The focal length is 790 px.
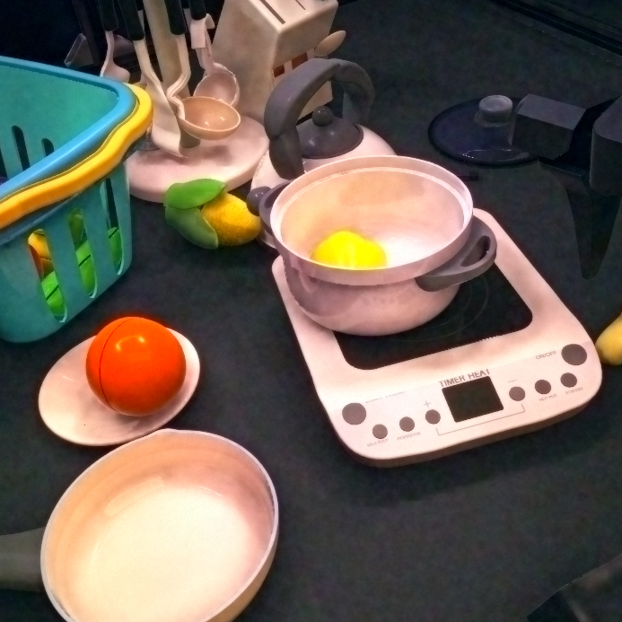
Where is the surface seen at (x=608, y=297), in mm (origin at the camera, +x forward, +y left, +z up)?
(512, -192, 9)

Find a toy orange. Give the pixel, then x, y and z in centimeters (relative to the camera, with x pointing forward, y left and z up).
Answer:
[151, 381], at (43.8, 8.9, -3.9)

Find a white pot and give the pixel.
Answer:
(377,188)

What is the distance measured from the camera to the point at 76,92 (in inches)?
21.82

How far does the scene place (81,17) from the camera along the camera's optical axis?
2.664ft

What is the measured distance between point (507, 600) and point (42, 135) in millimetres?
461

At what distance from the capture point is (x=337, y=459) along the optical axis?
0.438m

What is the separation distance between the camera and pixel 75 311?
1.798ft

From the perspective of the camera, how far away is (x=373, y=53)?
83.6 cm

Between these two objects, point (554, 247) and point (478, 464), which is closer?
point (478, 464)

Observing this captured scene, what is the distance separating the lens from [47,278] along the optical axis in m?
0.547

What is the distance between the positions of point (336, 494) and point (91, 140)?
25.8 centimetres

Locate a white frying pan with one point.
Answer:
(134, 520)

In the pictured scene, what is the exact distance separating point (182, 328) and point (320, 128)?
170mm

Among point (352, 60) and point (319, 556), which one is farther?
point (352, 60)

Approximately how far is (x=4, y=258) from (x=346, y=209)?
0.215 m

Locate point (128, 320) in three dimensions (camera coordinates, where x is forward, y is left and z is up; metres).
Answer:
(0.454, 0.105, -0.006)

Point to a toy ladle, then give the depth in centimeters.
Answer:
[222,119], 67.2 centimeters

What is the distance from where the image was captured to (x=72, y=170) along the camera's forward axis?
45.7cm

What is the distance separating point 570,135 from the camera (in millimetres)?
406
